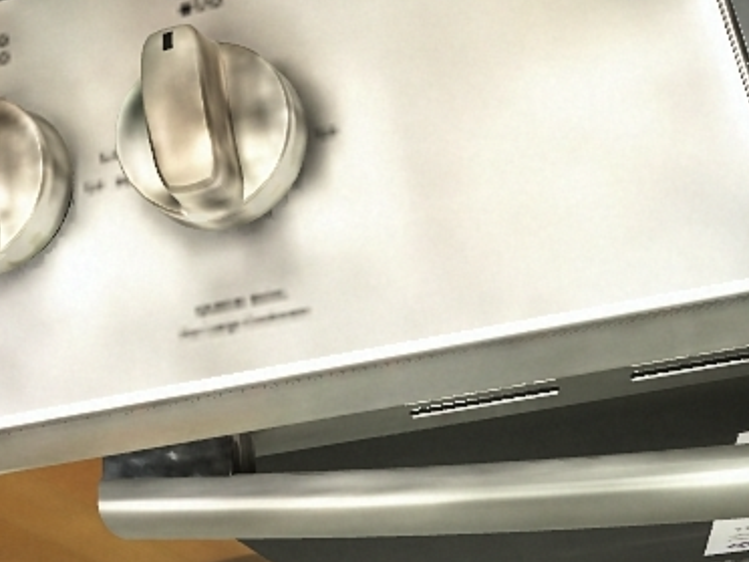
Set the gripper width for the stove knob seen at x=204, y=123: how wide is it in centimeters? Return JSON.
Answer:
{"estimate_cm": 5.2}
How far is the stove knob seen at x=204, y=123 from where the picture was taken in centimeters? Return JSON.
Answer:
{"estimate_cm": 24.5}
